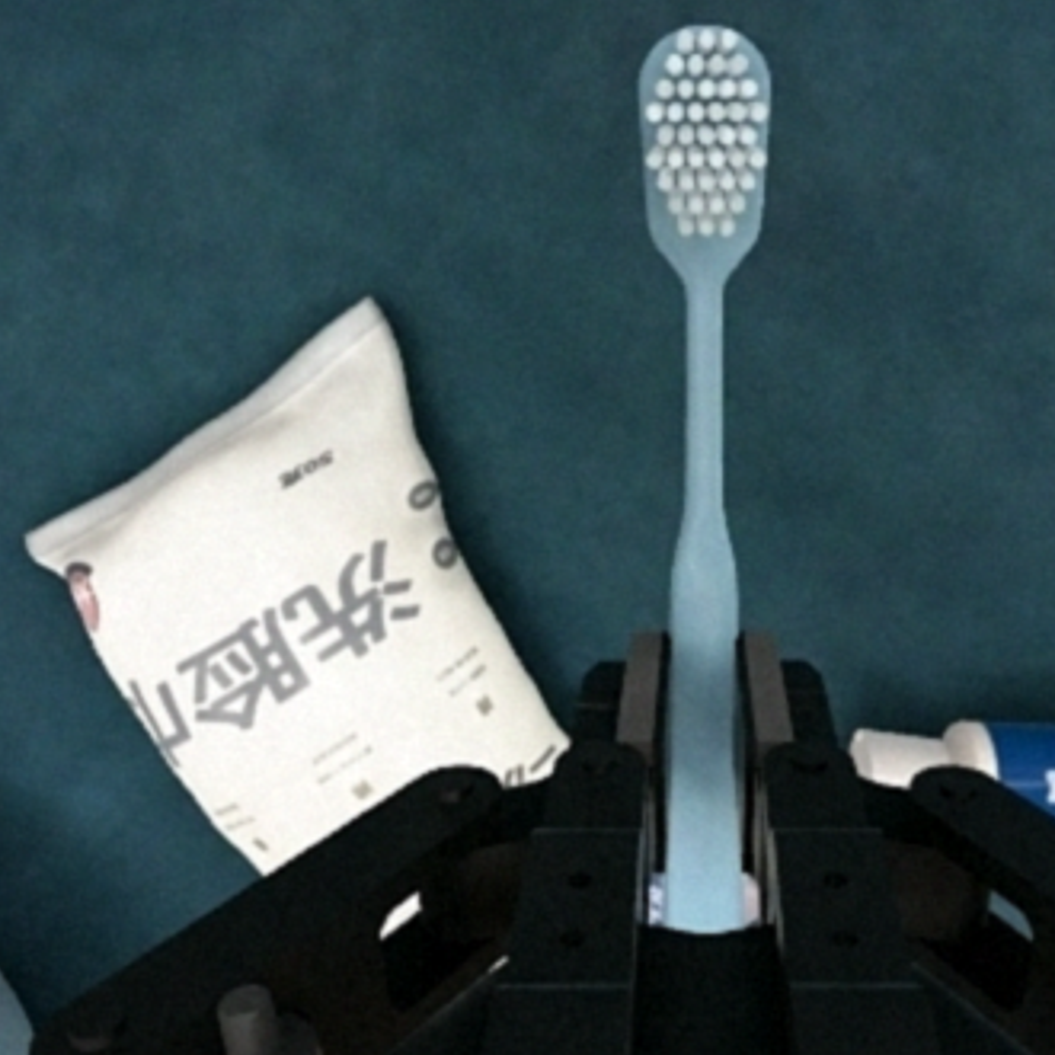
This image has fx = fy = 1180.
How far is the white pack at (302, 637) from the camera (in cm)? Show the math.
Physical span: about 8.7 cm
Edge pixels: (153, 736), (451, 540)
Span in the image = sqrt((451 - 153)^2 + (736 - 540)^2) = 357 px
Distance = focal length * physical span / span in the image = 1180 * 8.7 / 357 = 28.8 cm
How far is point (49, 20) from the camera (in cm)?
27.0
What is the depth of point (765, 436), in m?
0.296
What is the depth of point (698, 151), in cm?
15.0
